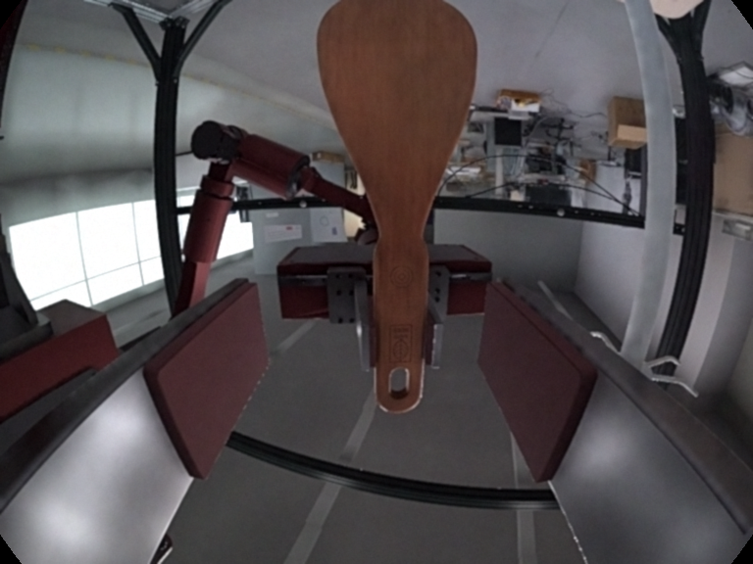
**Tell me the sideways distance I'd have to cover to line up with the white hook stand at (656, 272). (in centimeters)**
16.3 centimeters right.

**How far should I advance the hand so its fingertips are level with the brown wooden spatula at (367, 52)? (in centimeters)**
7.2 centimeters.

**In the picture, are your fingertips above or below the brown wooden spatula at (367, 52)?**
Below.

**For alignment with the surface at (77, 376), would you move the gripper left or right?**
Left.

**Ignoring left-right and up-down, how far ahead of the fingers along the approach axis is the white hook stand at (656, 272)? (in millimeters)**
58 millimeters.

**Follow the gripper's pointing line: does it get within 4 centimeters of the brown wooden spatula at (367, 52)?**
Nope.

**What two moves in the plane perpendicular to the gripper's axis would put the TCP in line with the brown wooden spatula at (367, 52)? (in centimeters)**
0.4 centimeters left, 9.9 centimeters up.

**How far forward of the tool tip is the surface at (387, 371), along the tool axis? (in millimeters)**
64 millimeters.

